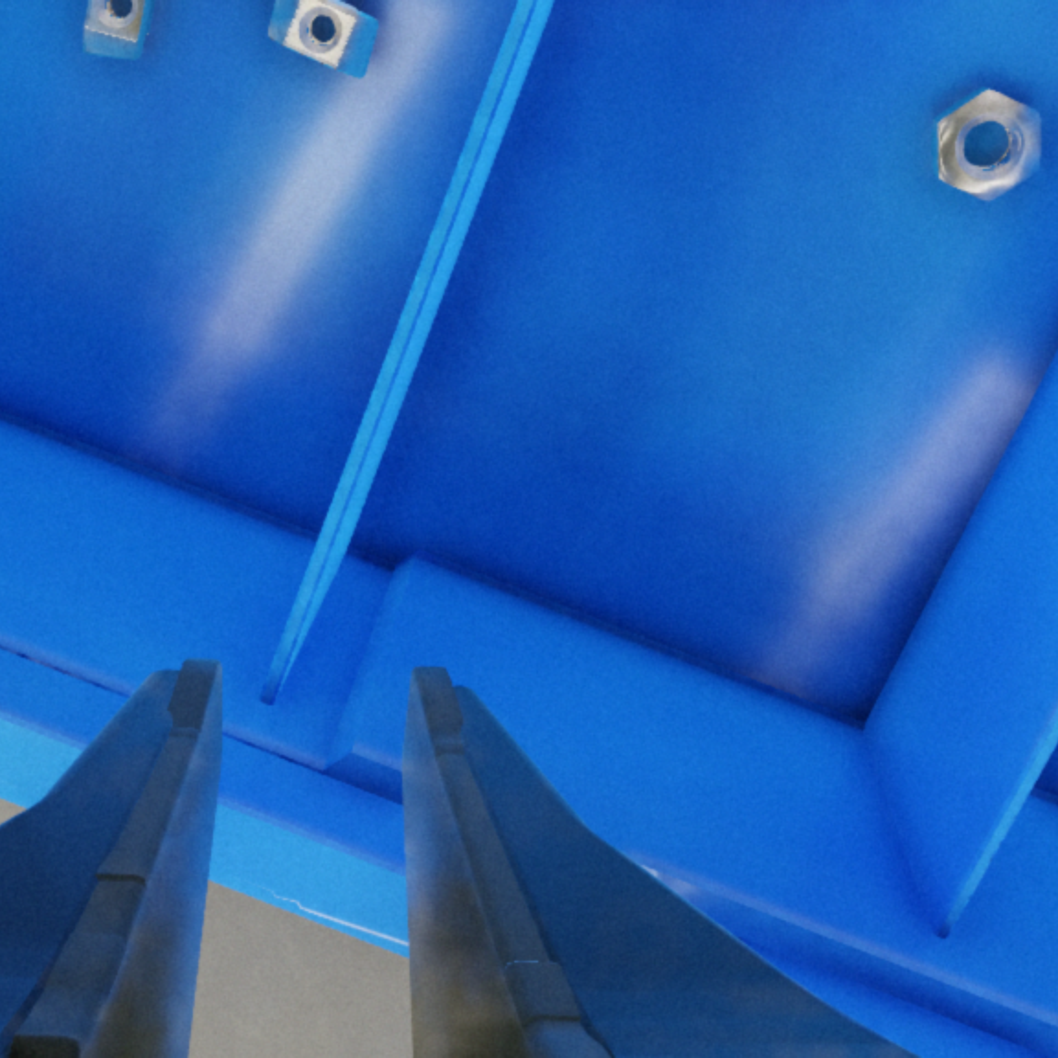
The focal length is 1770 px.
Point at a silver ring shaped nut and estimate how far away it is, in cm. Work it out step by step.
Position in the image: (948, 166)
Endpoints: (933, 119), (1039, 168)
Size in the image = √((1039 - 933)² + (168 - 119)²) = 117 px
Actual size ≈ 1.5 cm
Distance = focal length × actual size / size in the image = 1770 × 1.5 / 117 = 22.7 cm
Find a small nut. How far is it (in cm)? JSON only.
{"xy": [123, 43], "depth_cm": 23.9}
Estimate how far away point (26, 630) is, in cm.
20.5
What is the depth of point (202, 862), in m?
0.134
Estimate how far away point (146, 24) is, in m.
0.239
